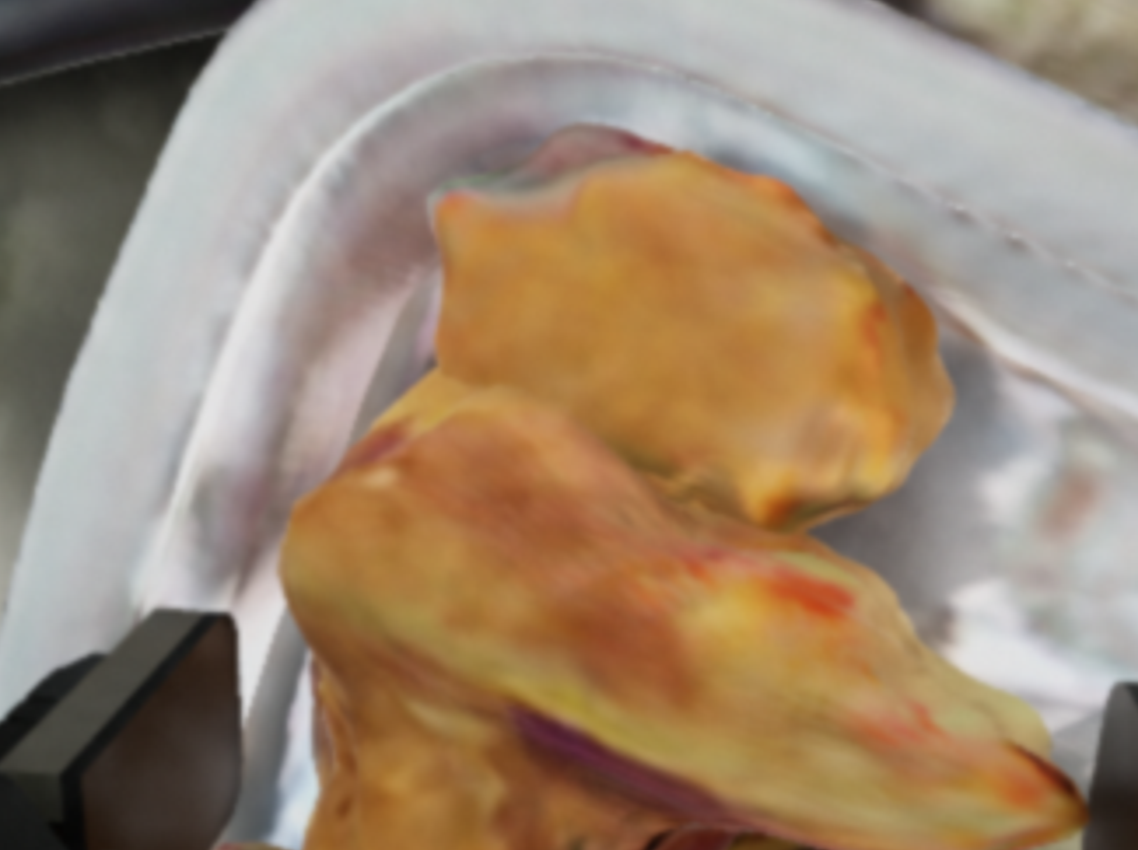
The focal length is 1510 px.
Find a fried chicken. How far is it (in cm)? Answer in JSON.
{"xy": [561, 662], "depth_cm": 13.3}
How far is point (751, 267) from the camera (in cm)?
14.2
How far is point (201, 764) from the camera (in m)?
0.140
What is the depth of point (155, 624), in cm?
13.9
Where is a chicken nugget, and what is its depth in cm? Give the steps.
Location: (667, 358)
Edges: (444, 185), (923, 450)
Span in the image = √((923 - 444)² + (450 - 185)²) = 547 px
Real span ≈ 5.5 cm
Distance = focal length · real span / span in the image = 1510 · 5.5 / 547 = 15.2 cm
